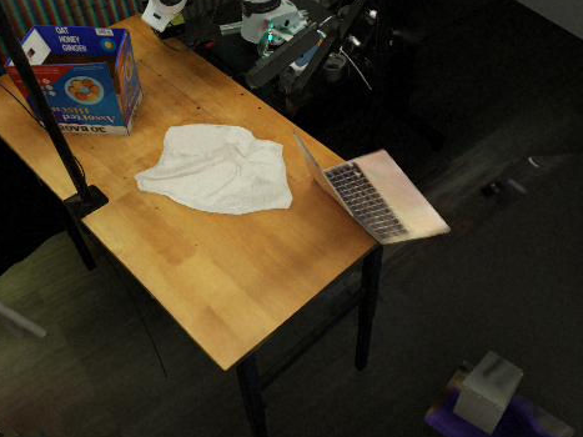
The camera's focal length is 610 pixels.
The white towel located at x=241, y=159 is at a depth of 5.3 feet.
The laptop located at x=377, y=209 lies at roughly 4.9 feet from the camera.
The distance between the camera and the surface at x=247, y=222 comes out to 4.9 feet.
From where the picture was taken, the surface at x=246, y=270 is about 4.7 feet away.
The surface at x=189, y=29 is at a depth of 7.1 feet.
